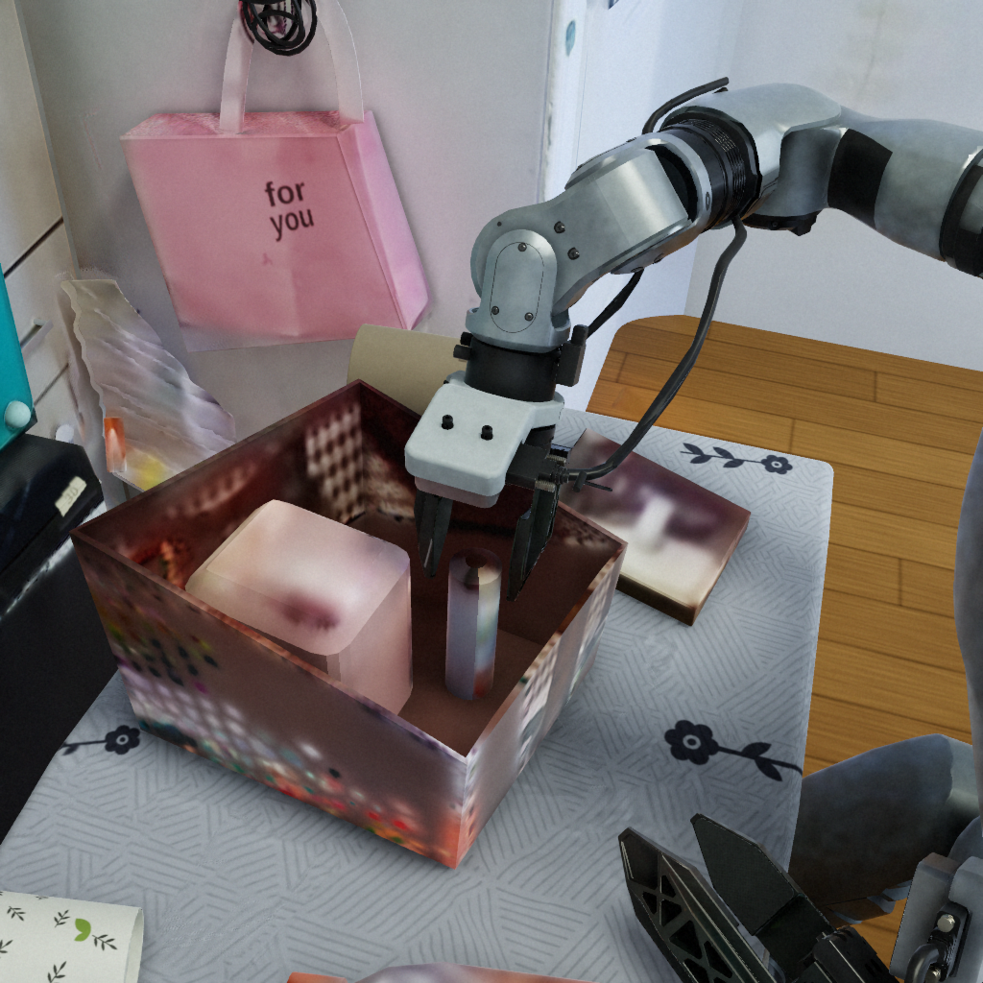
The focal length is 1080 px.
the small tube width estimate (meters) = 0.029
real distance the pink bag @ <295, 199> to the small tube @ <481, 600> (meters) = 0.817
farther of the pink bag @ <295, 199> and the small tube = pink bag
